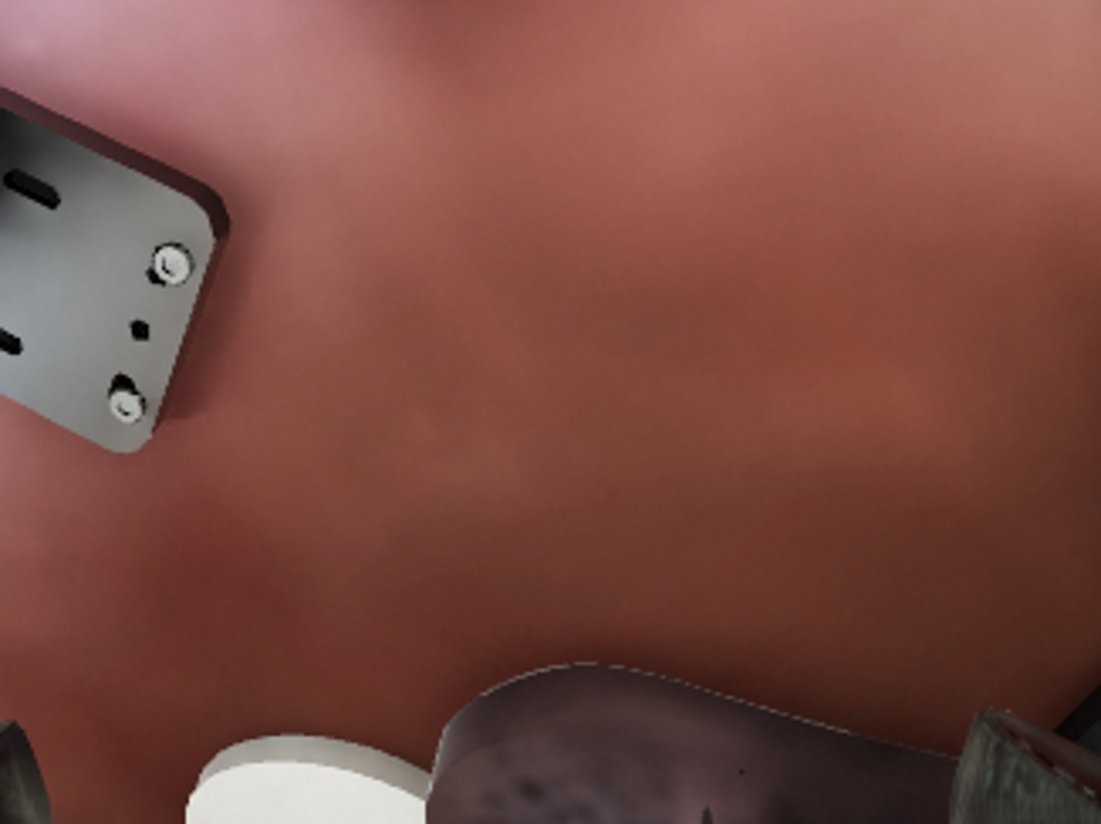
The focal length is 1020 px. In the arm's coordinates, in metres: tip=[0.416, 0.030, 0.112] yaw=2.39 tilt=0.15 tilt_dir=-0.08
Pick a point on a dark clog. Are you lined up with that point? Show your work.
Dark clog: at (558, 778)
Spot straight below the gripper: (569, 279)
Gap right in the image ~ 0.003 m
Gap up in the image ~ -0.114 m
Image right, in the arm's axes = (cos(yaw), sin(yaw)) = (cos(2.39), sin(2.39)) = (-0.731, 0.683)
Image up, in the arm's axes = (-sin(yaw), cos(yaw)) = (-0.683, -0.731)
Move = gap right * image right + gap up * image up = 0.003 * (-0.731, 0.683) + (-0.114) * (-0.683, -0.731) = (0.076, 0.085) m
Target = tip + move = (0.416, 0.030) + (0.076, 0.085) = (0.492, 0.115) m
Distance to move = sqrt(0.076**2 + 0.085**2) = 0.114 m
Lined up (within 0.02 m)? 0.114 >= 0.02, so no
